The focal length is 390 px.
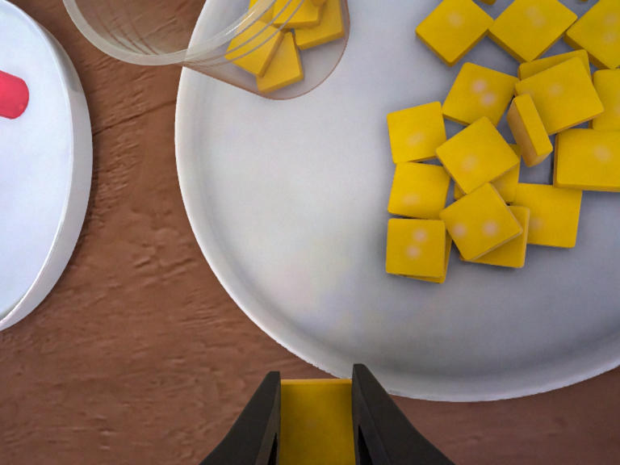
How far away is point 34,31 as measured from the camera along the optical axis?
0.255 meters

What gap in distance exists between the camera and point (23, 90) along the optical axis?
252 mm

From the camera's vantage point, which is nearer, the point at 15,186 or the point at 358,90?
the point at 358,90

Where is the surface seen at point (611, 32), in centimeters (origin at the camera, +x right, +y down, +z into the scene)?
(10.9, -7.2, 14.2)

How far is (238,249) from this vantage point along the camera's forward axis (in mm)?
198

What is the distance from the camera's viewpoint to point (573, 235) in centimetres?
14.4

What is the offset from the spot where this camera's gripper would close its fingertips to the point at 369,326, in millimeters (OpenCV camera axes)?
(25, -1, 65)

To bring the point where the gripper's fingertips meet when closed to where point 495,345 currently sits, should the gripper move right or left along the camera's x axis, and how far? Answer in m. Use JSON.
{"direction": "right", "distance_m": 0.072}

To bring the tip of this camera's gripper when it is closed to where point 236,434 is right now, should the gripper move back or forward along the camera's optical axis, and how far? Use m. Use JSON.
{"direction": "back", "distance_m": 0.034}

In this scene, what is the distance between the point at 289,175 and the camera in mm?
190

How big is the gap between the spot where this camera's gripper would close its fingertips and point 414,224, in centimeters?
7.8

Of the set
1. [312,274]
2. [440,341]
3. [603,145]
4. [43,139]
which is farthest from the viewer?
[43,139]

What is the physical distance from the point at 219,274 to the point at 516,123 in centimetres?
13.8

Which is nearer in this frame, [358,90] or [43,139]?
[358,90]

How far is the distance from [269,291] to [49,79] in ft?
0.663

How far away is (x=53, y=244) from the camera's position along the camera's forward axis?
9.03 inches

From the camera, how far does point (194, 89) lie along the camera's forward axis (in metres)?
0.201

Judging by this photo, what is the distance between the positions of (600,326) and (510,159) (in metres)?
0.069

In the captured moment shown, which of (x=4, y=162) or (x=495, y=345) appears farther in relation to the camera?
(x=4, y=162)

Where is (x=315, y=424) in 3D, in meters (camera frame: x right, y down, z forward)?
(0.001, 0.053, 0.108)

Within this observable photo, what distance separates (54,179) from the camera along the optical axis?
9.70 inches

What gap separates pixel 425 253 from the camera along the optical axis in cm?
15.7

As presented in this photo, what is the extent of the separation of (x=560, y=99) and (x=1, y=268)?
1.070 feet

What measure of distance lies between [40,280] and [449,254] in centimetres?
23.1

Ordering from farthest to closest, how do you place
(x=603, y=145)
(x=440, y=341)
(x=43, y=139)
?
(x=43, y=139) → (x=440, y=341) → (x=603, y=145)

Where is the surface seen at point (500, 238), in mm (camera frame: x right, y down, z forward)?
(69, 2, 143)

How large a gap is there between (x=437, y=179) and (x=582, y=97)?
56 mm
